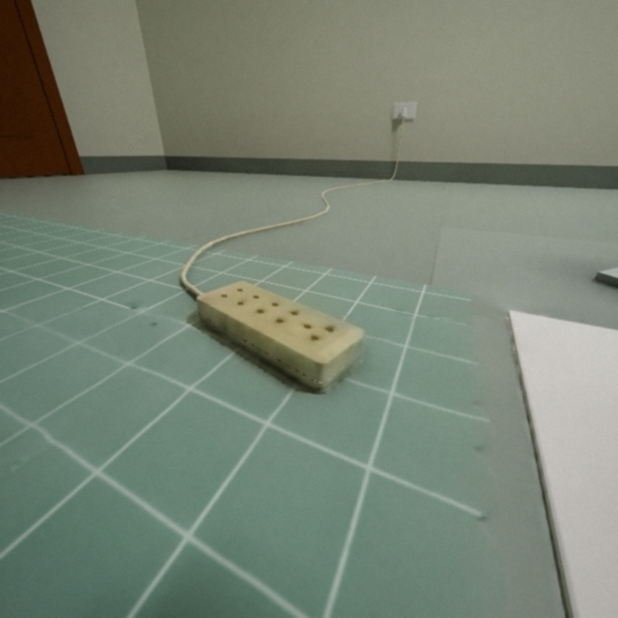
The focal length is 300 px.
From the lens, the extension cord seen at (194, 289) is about 31.2 centimetres away.
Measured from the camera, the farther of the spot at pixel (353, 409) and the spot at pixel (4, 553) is the spot at pixel (353, 409).
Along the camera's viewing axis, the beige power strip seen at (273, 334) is 20.6 centimetres out.
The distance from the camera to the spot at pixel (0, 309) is 28.6 centimetres.
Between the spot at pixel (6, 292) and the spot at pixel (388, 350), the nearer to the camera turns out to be the spot at pixel (388, 350).
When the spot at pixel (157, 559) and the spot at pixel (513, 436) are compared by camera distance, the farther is the spot at pixel (513, 436).
